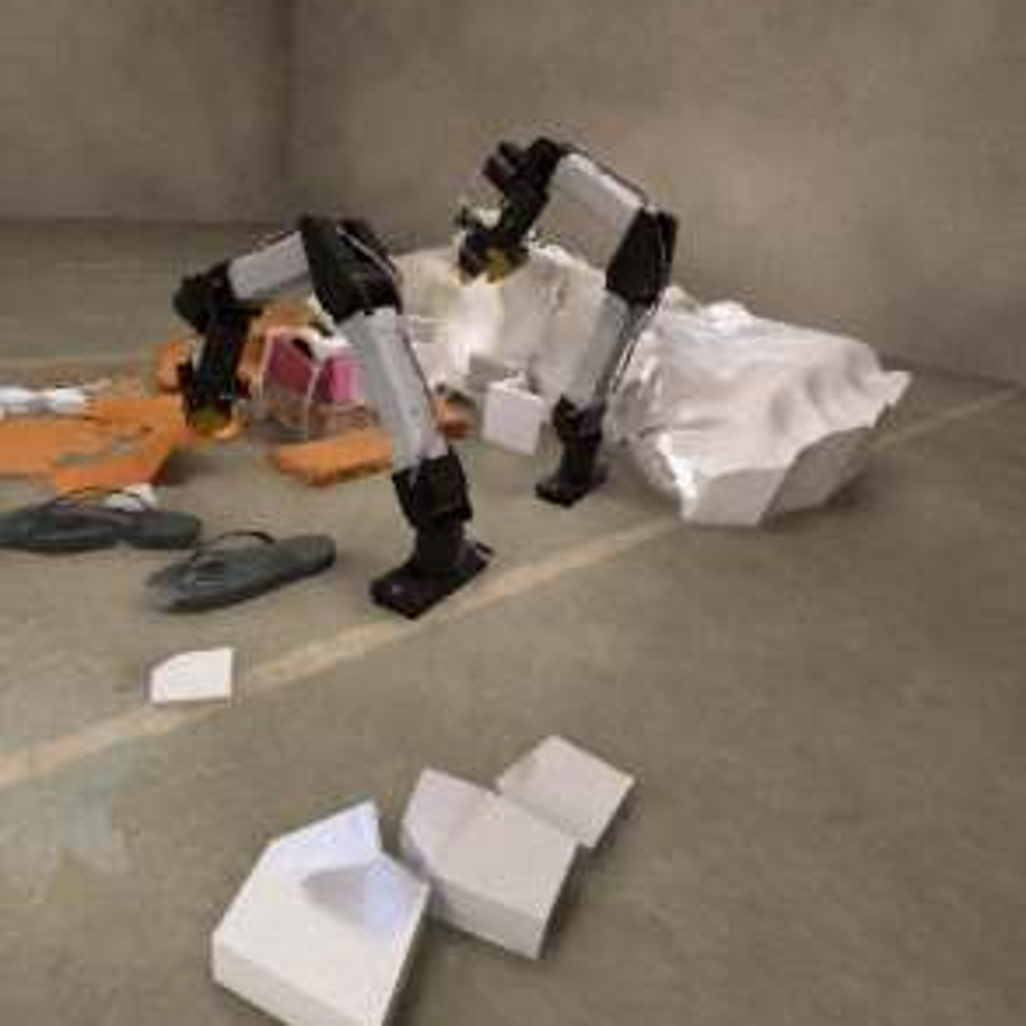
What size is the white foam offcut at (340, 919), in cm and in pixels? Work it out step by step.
Real span ~ 12.5 cm
Opposite edges: (255, 868), (412, 963)
Span in pixels = sqrt((412 - 255)**2 + (963 - 868)**2) = 184 px
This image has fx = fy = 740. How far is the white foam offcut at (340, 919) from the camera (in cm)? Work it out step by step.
Depth = focal length * real span / span in pixels = 740 * 12.5 / 184 = 50.3 cm
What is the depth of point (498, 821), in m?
0.580
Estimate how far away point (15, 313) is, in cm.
188.4
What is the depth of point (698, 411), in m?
1.369
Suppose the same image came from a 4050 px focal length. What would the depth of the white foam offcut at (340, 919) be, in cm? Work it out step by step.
Depth = focal length * real span / span in pixels = 4050 * 12.5 / 184 = 275.1 cm
